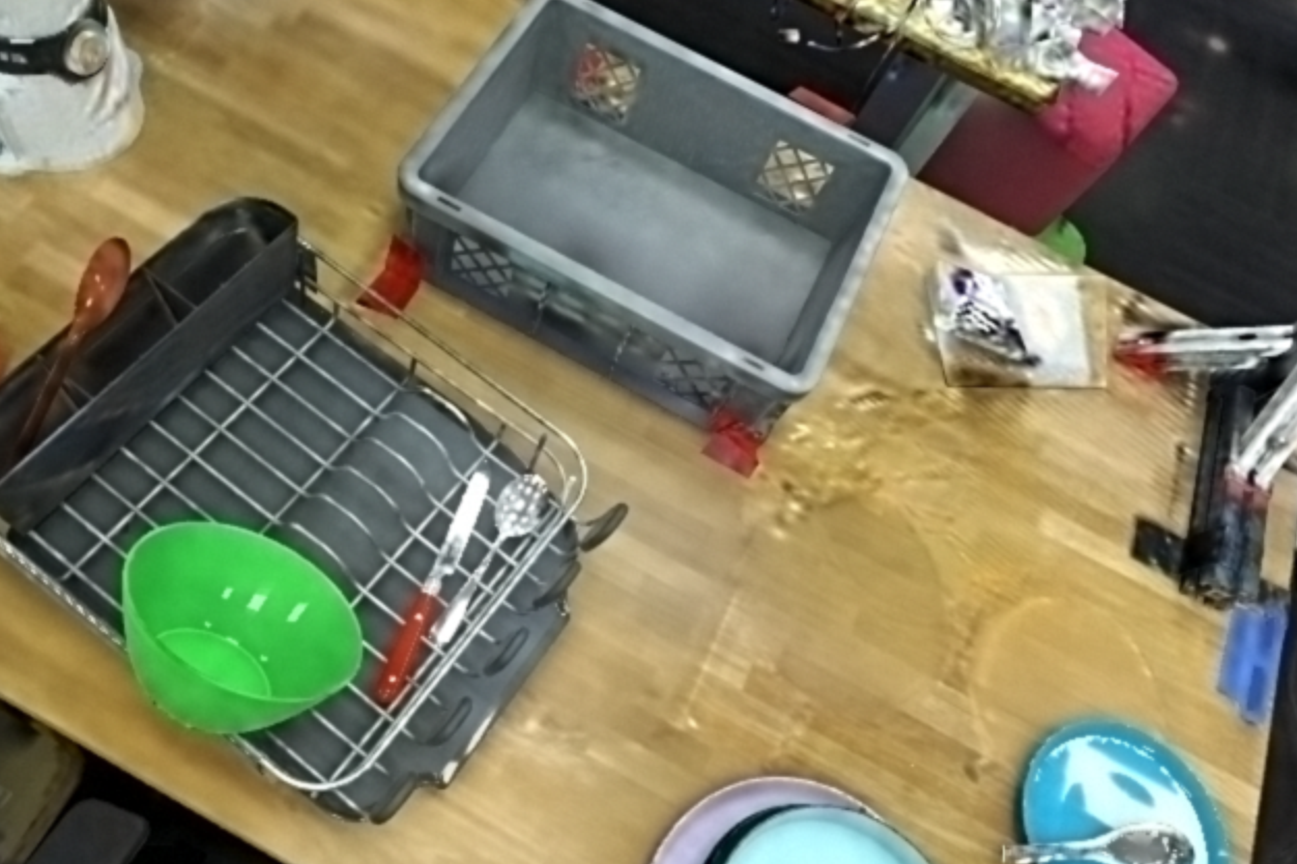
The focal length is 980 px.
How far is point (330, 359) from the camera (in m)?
0.837
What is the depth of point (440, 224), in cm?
85.9
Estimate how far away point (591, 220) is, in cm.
97.9
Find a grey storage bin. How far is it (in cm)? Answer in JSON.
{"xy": [724, 295], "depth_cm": 96.5}
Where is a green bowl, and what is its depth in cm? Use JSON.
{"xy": [187, 620], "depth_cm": 66.3}
